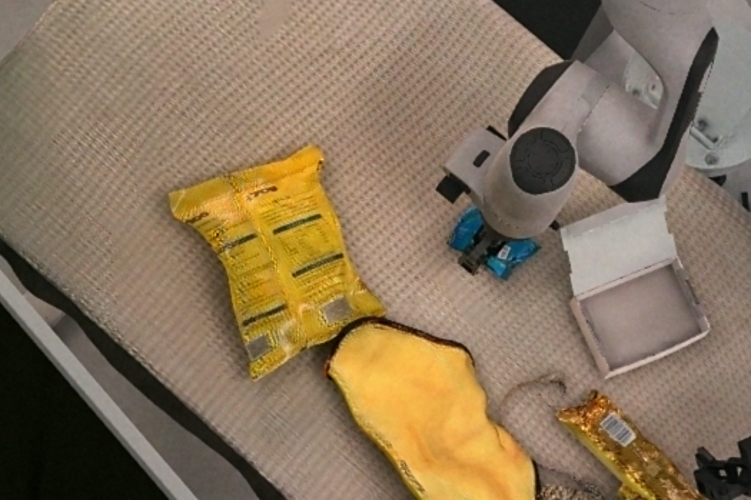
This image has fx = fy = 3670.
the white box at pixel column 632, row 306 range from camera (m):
4.2
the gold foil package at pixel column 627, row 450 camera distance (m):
4.1
